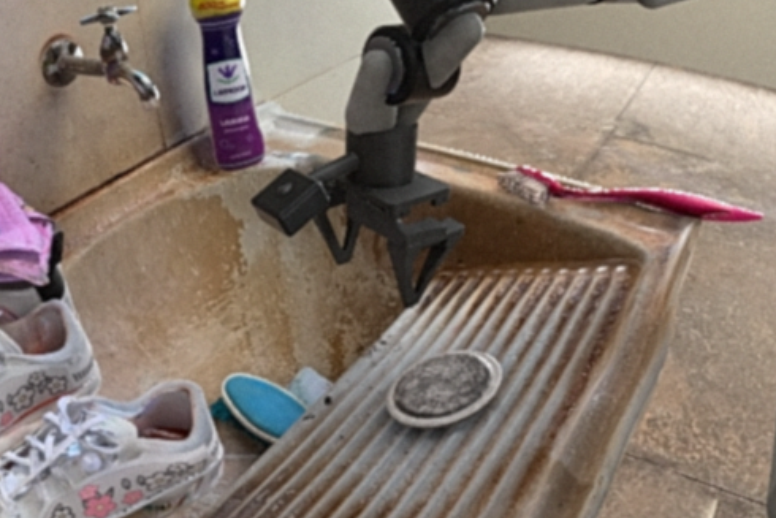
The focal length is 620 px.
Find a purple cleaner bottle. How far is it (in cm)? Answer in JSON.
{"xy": [228, 51], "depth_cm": 64.9}
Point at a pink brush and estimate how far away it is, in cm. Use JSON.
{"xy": [653, 197], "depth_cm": 58.8}
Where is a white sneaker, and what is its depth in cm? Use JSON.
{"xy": [98, 450], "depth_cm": 29.0}
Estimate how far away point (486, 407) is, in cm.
47.2
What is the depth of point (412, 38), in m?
0.389
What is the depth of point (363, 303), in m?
0.762
